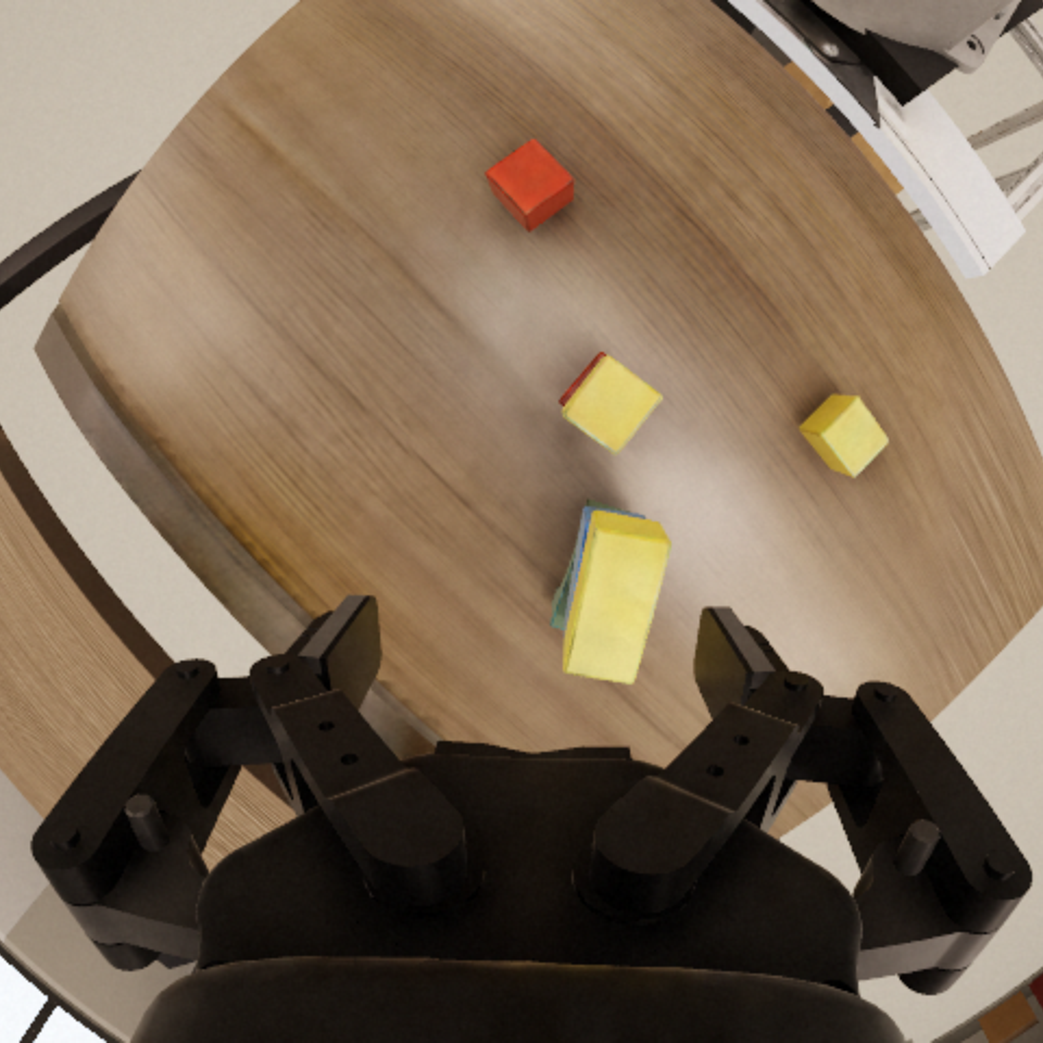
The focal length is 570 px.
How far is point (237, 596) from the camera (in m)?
0.308
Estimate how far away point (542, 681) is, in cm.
31.8
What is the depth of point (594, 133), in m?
0.242
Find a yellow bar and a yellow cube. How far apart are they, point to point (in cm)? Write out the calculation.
Yellow bar: pixel (620, 585), depth ≈ 20.8 cm
Yellow cube: pixel (589, 409), depth ≈ 22.2 cm
Offset in the image plane ≈ 6.9 cm
Depth offset = 22.2 - 20.8 = 1.4 cm
Total distance = √(offset in the image plane² + depth offset²) = √(6.9² + 1.4²) = 7.0 cm
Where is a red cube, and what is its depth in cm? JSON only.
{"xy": [546, 183], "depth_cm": 22.3}
